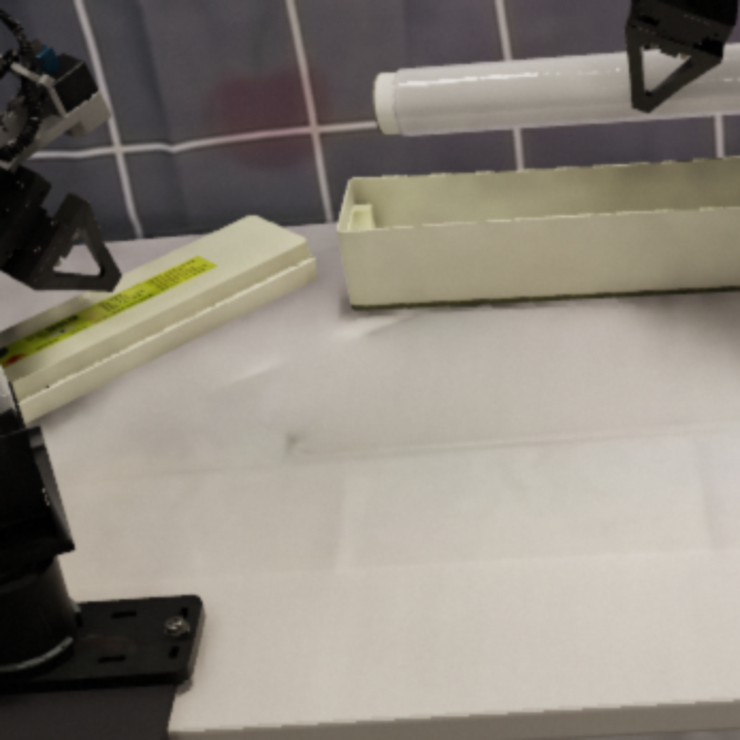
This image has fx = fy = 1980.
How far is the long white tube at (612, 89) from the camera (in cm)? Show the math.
True span: about 4.6 cm
Edges: (610, 53), (614, 121)
Apparent span = sqrt((614 - 610)^2 + (121 - 53)^2) = 68 px
Distance from the camera = focal length * true span / apparent span = 1980 * 4.6 / 68 = 133.9 cm
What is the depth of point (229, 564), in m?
1.20
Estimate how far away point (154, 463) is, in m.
1.30
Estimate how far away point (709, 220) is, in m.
1.38
